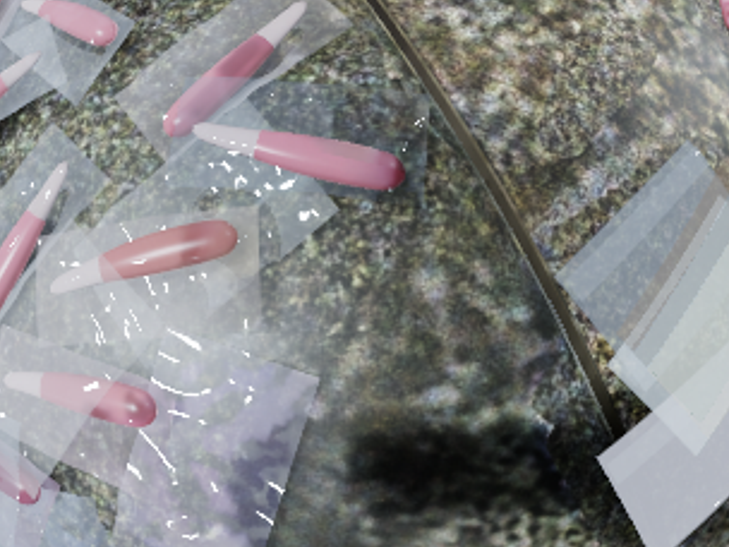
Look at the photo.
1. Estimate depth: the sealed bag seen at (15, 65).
approx. 22.6 cm
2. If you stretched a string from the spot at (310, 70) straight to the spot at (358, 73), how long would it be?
approx. 2.4 cm
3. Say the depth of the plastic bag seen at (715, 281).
approx. 21.9 cm
